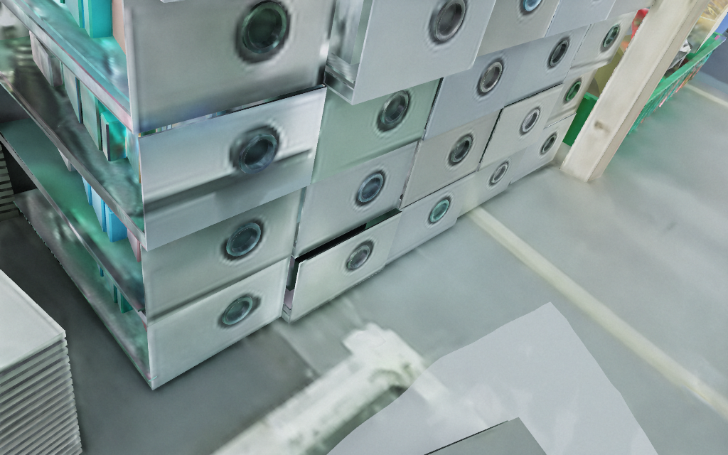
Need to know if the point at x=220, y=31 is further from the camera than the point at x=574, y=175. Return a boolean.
false

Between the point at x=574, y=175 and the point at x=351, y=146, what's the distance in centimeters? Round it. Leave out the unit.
42

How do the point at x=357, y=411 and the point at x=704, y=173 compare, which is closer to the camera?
point at x=357, y=411

